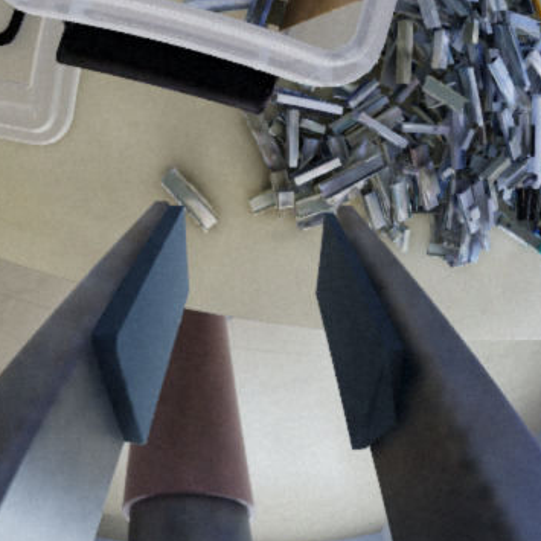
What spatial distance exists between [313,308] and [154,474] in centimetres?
29.1

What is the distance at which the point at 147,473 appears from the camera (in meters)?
0.403

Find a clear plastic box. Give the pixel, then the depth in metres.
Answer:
(137, 19), 0.107 metres

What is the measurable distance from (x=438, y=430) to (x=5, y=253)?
34.1cm

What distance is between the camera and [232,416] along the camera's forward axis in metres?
0.534

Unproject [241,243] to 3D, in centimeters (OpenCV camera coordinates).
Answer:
(-2.4, -2.2, 29.9)

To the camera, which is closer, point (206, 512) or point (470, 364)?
point (470, 364)

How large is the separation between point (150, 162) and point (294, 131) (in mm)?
110

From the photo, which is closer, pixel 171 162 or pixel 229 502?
pixel 171 162

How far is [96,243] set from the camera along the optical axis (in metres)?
0.276

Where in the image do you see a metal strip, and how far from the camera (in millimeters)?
(334, 188), 257 millimeters

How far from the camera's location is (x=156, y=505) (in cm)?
36.8

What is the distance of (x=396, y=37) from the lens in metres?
0.226

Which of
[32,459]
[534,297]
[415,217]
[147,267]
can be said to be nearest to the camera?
[32,459]

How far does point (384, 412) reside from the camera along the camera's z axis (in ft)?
0.136

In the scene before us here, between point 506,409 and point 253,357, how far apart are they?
1370 millimetres

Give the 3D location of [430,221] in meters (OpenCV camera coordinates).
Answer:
(0.152, -0.041, 0.324)

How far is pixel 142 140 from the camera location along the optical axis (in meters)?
0.245

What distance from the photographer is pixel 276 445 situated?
167.9cm
